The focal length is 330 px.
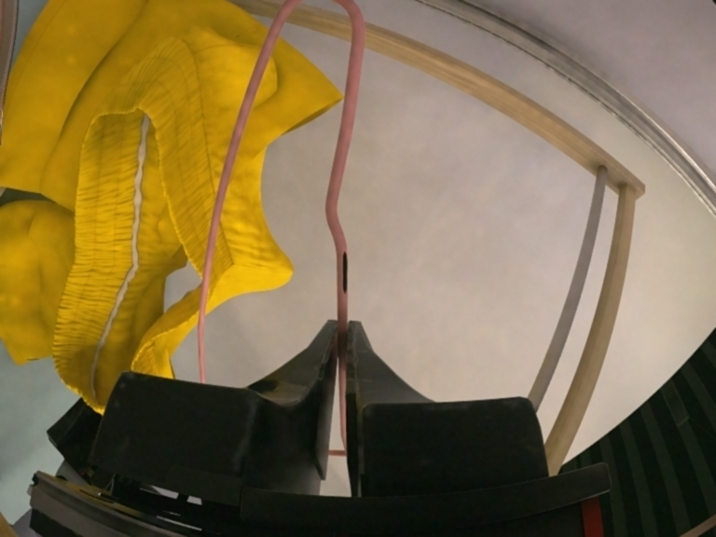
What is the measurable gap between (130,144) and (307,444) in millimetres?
223

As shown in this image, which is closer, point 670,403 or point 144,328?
point 144,328

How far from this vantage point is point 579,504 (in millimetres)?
25

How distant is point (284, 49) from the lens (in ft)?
0.76

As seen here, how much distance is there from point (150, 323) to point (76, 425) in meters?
0.17

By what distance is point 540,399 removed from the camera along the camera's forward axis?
0.17m

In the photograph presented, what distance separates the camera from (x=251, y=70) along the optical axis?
0.20m

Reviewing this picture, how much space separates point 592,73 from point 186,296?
469 mm

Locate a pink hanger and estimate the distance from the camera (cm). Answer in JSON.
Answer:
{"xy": [343, 289], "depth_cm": 12.1}

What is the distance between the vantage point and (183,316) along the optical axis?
0.846ft

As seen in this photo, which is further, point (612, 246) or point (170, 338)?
point (170, 338)

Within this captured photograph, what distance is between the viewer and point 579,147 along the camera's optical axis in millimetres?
234

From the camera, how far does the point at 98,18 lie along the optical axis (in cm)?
18.8

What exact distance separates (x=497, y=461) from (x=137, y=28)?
1.305 ft

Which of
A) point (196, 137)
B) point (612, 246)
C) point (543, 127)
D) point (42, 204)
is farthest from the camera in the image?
point (42, 204)

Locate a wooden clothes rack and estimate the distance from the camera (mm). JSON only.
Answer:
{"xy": [447, 70], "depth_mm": 252}

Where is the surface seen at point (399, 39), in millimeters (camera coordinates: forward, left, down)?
(250, -37, -206)

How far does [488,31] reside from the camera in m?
0.29

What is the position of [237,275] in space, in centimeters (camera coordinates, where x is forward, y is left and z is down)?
(33.1, 12.5, 0.7)
